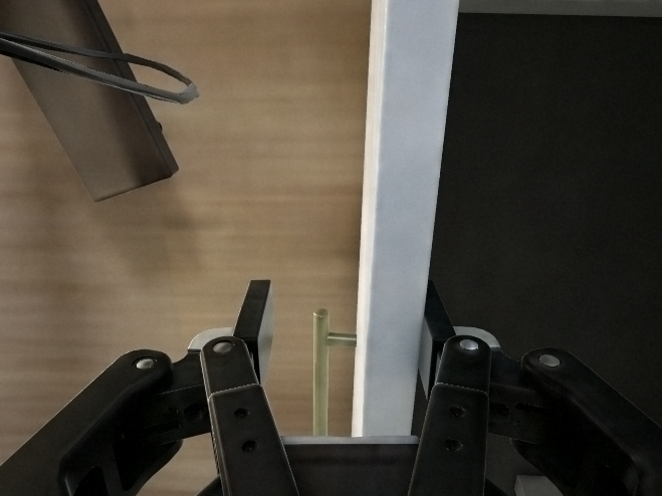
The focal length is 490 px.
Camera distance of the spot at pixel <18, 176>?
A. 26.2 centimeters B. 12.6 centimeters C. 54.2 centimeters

C

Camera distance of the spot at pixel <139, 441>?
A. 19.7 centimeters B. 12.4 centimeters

B

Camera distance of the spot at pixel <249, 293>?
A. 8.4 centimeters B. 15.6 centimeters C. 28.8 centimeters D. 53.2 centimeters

B

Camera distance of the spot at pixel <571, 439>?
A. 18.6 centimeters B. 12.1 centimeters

B

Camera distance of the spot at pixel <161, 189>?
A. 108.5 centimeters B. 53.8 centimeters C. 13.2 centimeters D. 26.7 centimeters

B

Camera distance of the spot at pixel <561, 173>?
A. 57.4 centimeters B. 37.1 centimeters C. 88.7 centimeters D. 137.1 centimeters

B

